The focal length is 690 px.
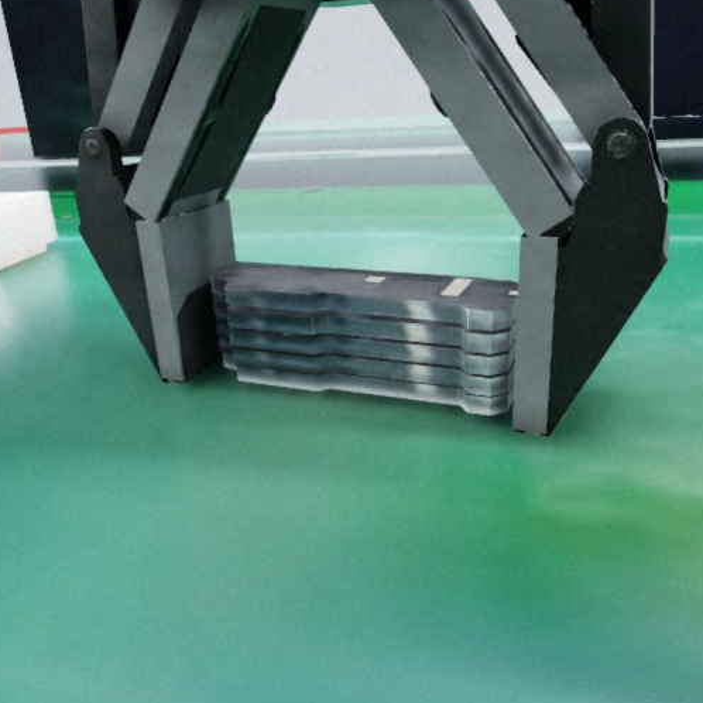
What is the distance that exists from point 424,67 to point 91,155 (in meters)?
0.07

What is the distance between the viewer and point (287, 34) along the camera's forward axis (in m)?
0.14

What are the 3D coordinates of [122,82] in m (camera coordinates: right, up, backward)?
(-0.046, 0.054, -0.139)

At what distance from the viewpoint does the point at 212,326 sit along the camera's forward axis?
0.539 ft

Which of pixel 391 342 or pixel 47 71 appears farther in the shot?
pixel 47 71

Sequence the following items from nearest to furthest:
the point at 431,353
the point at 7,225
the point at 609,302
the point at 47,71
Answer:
the point at 609,302
the point at 431,353
the point at 7,225
the point at 47,71

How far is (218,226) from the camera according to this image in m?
0.16

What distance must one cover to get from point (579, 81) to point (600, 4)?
11mm

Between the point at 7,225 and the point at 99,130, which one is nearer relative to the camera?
the point at 99,130

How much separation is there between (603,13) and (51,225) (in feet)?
0.88

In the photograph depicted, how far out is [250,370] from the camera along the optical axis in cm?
15.2

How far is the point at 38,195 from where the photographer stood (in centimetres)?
29.9

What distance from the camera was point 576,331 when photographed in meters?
0.12

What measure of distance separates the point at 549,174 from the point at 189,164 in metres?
0.07

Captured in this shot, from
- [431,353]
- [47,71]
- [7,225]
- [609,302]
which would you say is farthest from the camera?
[47,71]

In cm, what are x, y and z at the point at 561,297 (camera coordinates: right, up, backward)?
(3.5, 0.9, -11.6)

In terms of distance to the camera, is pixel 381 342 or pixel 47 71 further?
pixel 47 71

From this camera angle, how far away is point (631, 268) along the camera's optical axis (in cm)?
11.0

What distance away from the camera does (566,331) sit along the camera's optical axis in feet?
0.39

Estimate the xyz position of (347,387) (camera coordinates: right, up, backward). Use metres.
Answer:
(-0.001, -0.008, -0.146)

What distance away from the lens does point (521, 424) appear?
0.13 metres

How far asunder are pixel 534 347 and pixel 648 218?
28 mm

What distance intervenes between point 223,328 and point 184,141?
0.04 metres
